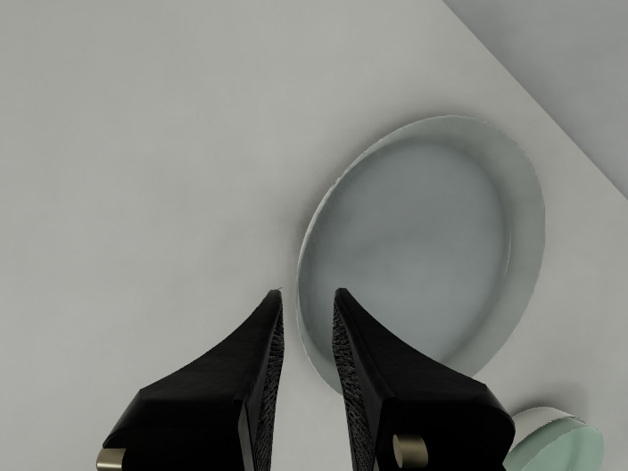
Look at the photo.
<question>Advance the TCP 0.02 m along its approach direction: would it remain short of pixel <392, 296>?</question>
<answer>Yep.</answer>
<question>Would you say pixel <392, 296> is left or right of the gripper?</question>
<answer>Aligning the TCP with pixel <392, 296> requires a shift to the right.</answer>
<question>Sideways, where's pixel <378, 293> compared to the fingertips? I need it in meters.</question>
<answer>The sideways correction needed to align the end effector with pixel <378, 293> is 0.047 m right.</answer>
<question>Does pixel <550, 398> lie closer than 0.7 m to the tips of the claw?</question>
<answer>Yep.</answer>
<question>Teleop check — nudging the hand 0.11 m forward, would it still be short of pixel <378, 293>?</question>
<answer>Nope.</answer>
